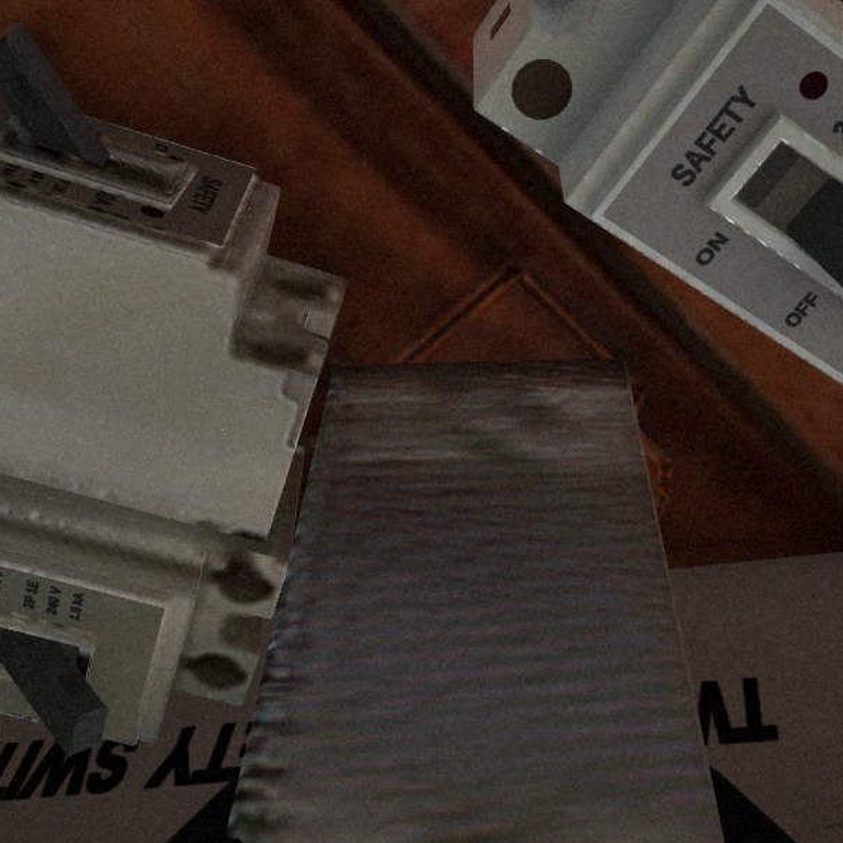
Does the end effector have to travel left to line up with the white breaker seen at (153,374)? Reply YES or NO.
YES
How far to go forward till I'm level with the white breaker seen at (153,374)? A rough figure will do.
Close to 9 cm.
